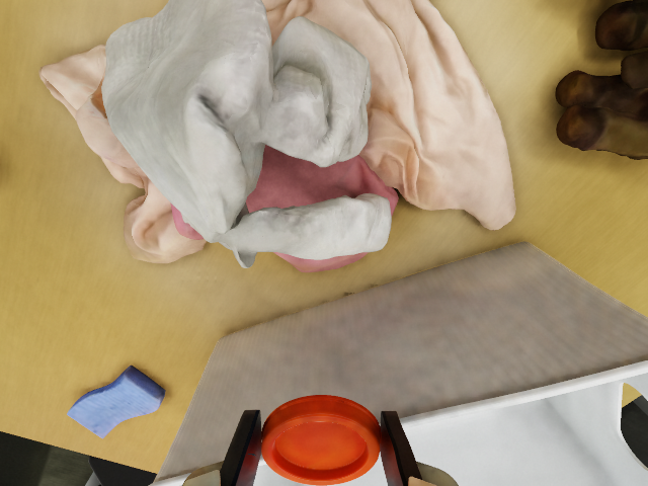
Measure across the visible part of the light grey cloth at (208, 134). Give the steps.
Physical size ≈ 12.6 cm
Edges: (124, 147), (366, 112)
Size in the image = √((366 - 124)² + (147 - 112)²) = 245 px
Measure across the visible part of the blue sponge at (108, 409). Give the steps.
Physical size ≈ 11.0 cm
Edges: (83, 425), (153, 381)
Size in the image = √((153 - 83)² + (425 - 381)²) = 83 px
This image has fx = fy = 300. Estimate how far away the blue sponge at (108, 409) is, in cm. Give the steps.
Depth = focal length · physical size / size in the image = 300 · 11.0 / 83 = 39.8 cm
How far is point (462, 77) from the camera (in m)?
0.230
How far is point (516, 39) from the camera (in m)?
0.226
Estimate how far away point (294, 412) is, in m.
0.117
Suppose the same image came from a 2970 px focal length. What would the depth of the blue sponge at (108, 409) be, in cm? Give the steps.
Depth = focal length · physical size / size in the image = 2970 · 11.0 / 83 = 393.6 cm
